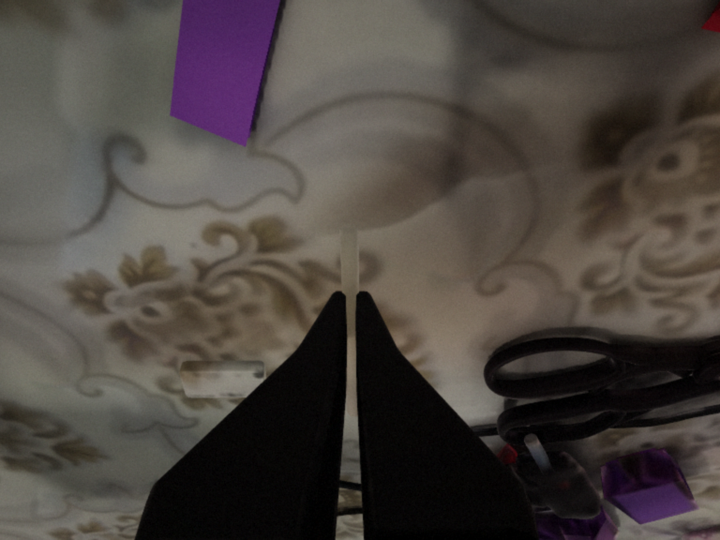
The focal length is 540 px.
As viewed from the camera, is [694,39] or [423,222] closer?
[694,39]

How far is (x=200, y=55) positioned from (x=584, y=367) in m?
0.230

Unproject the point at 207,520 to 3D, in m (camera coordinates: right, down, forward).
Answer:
(-0.018, 0.029, 0.063)

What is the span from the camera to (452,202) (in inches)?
7.90

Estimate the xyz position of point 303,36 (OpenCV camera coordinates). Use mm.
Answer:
(-17, -69, 158)

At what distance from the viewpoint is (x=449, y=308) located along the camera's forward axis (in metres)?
0.243

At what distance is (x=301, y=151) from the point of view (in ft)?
0.608

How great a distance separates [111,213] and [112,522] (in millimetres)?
327

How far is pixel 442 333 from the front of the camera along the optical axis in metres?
0.255

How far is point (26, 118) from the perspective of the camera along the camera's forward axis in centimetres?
17.7

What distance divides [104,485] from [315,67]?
0.342m

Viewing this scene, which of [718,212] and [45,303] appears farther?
[45,303]

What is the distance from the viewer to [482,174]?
19.2 cm

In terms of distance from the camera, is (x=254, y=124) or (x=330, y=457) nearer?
(x=330, y=457)

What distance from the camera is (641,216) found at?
0.204 meters

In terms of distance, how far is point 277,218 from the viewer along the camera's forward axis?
0.678 ft

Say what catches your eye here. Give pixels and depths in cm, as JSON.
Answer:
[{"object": "small white block", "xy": [199, 383], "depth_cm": 27.2}, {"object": "purple paper strip", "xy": [216, 69], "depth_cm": 16.2}, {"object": "black glue gun", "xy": [563, 486], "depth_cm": 31.5}]

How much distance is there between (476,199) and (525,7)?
6.8 cm
